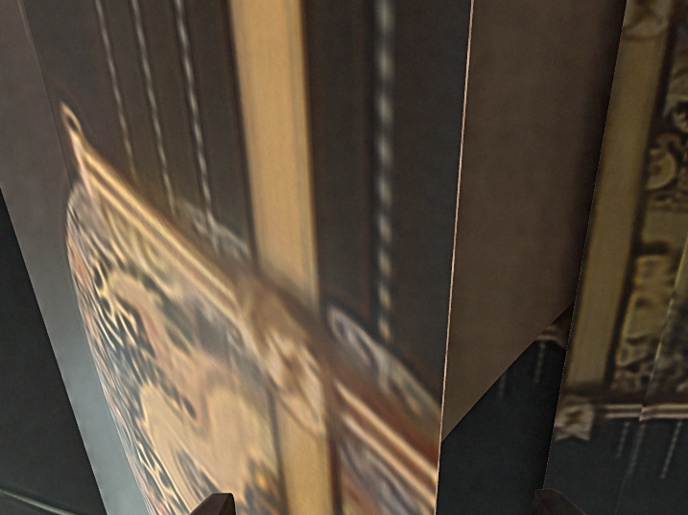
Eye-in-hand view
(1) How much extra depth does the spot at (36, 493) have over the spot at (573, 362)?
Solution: roughly 104 mm
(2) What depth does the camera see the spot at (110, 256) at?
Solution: roughly 120 mm
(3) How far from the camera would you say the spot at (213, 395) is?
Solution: roughly 107 mm
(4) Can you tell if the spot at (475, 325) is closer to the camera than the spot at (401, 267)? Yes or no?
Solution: no
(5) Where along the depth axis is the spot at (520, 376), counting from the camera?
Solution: roughly 233 mm
